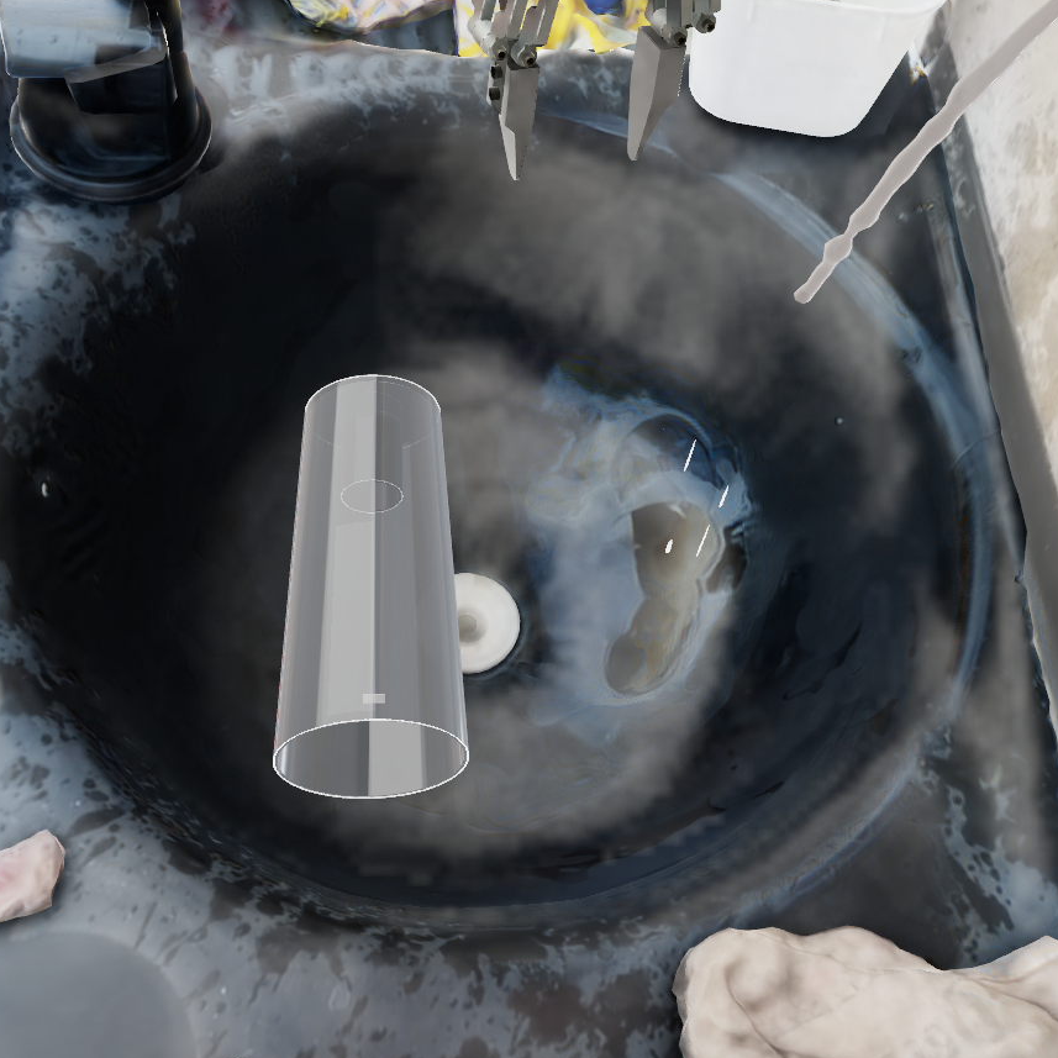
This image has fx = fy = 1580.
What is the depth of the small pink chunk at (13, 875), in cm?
61.8
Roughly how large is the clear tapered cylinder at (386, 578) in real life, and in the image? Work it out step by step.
Actual size ≈ 21.9 cm
Edges: (367, 798), (405, 379)
Apparent size = √((405 - 367)² + (798 - 379)²) = 421 px
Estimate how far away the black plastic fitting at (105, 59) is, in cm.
75.2
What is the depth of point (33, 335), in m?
0.75
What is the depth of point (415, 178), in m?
0.87
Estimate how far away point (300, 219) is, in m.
0.86
